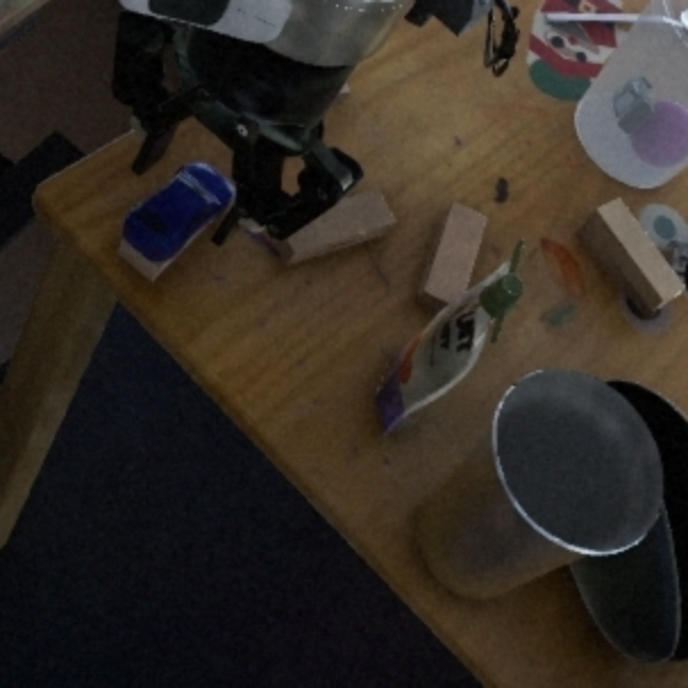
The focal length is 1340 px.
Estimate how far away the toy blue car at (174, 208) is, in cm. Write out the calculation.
Physical size ≈ 3.0 cm
Opposite edges: (160, 191), (196, 233)
Size in the image = √((196 − 160)² + (233 − 191)²) = 55 px
Depth = focal length × physical size ÷ size in the image = 1340 × 3.0 ÷ 55 = 73.1 cm
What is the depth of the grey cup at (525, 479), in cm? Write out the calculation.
Physical size ≈ 13.3 cm
Opposite edges: (420, 518), (651, 435)
Size in the image = √((651 − 420)² + (518 − 435)²) = 245 px
Depth = focal length × physical size ÷ size in the image = 1340 × 13.3 ÷ 245 = 72.7 cm
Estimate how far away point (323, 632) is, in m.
1.244
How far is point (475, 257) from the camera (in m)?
0.828
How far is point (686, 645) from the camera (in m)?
0.755
